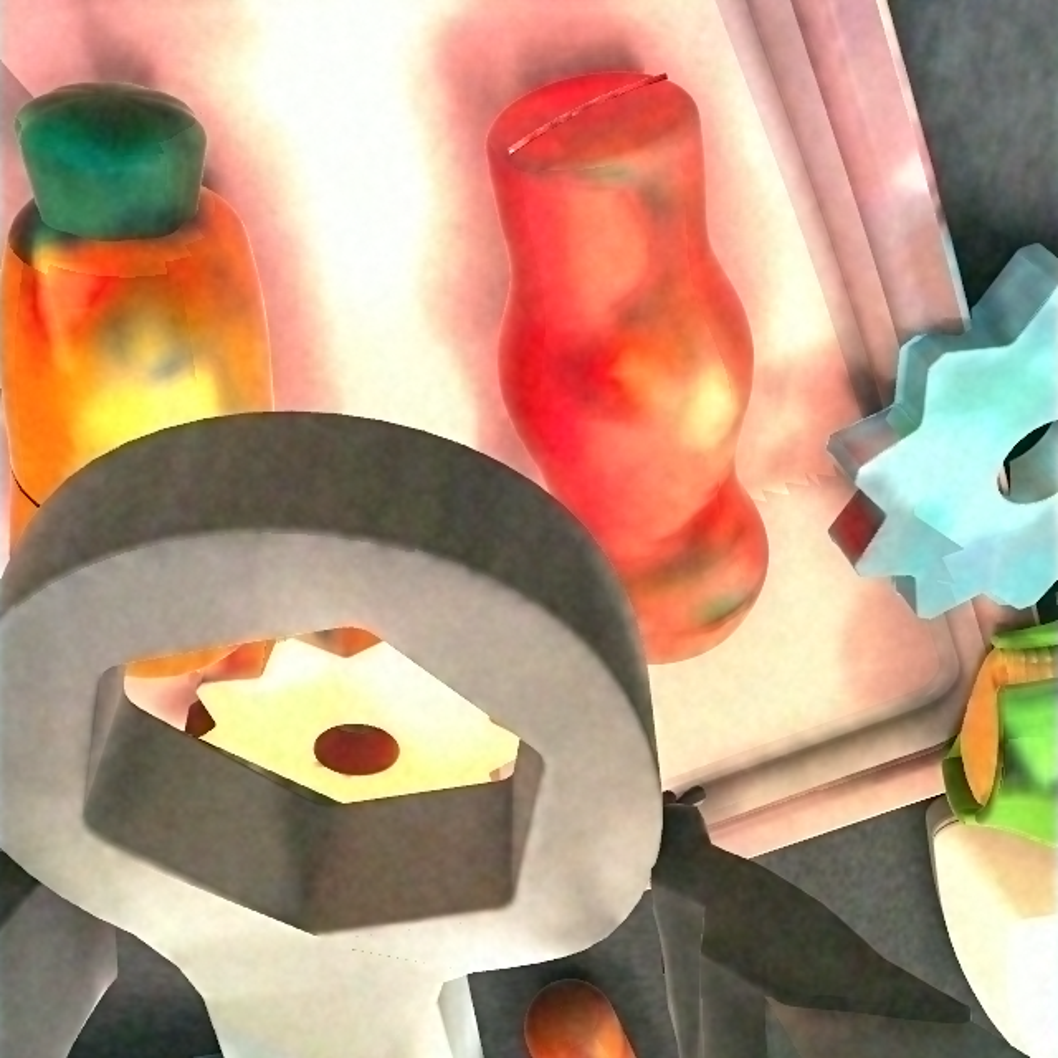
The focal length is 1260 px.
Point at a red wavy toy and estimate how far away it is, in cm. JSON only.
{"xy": [627, 230], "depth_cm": 12.0}
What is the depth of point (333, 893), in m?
0.08
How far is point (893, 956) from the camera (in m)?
0.27
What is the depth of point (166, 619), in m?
0.06
